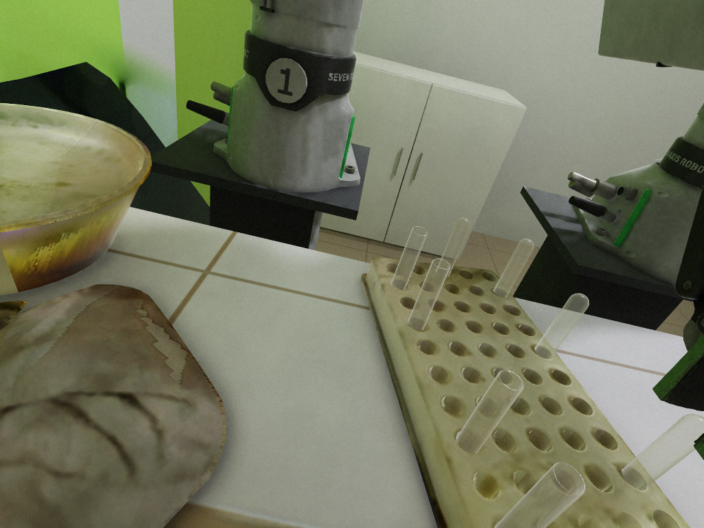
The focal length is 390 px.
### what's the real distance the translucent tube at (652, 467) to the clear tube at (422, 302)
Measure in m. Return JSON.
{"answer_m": 0.137}

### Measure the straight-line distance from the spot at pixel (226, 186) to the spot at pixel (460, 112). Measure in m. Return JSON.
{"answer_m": 1.646}

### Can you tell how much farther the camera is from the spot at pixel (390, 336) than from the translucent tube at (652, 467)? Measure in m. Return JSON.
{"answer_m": 0.078}

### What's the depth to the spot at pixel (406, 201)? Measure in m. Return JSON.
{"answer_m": 2.089}

